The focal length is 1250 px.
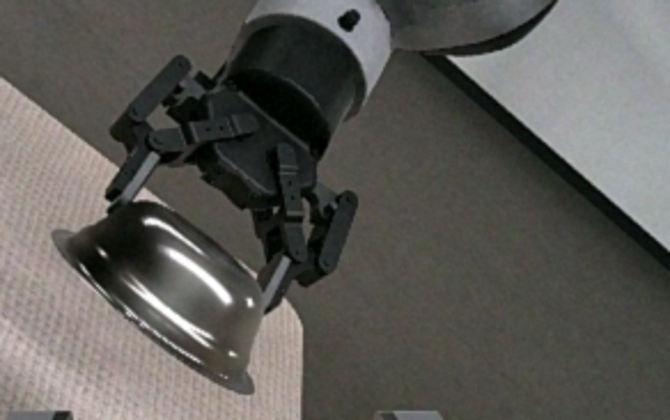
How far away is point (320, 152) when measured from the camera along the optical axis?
73.5cm

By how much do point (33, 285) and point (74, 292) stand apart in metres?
0.04

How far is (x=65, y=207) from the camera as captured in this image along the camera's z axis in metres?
0.97

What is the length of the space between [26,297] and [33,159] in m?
0.19

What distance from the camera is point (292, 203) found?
696mm

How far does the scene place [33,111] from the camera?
3.477ft

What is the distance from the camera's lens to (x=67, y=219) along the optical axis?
96.2 centimetres

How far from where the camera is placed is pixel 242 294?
0.61 meters

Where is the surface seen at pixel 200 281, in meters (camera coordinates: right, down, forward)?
(-0.064, 0.034, 0.595)

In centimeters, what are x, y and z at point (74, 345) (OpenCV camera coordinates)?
(-17.7, 9.2, 83.8)

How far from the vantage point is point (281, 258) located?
683 millimetres

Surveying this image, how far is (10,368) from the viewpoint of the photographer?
0.77 m

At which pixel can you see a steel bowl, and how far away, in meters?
(189, 278), 0.593 meters
